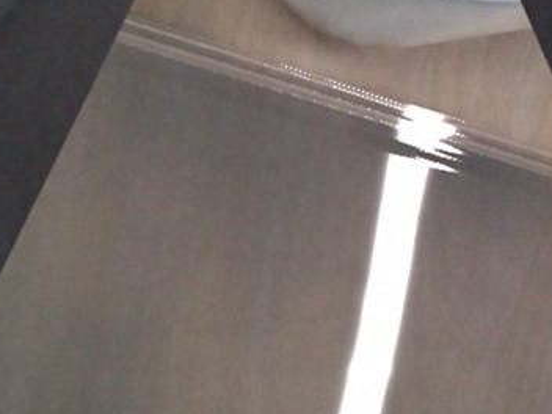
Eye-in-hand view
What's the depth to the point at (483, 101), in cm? It's about 24.9 cm away.
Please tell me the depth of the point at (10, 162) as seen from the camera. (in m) The camera is 0.075 m from the point at (10, 162).
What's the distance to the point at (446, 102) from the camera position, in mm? It's about 247 mm away.
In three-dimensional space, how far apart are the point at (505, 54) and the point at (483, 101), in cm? Somewhere around 1.3 cm.
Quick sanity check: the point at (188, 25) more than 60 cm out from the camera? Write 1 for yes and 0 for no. 0
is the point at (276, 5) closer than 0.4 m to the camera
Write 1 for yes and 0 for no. 1
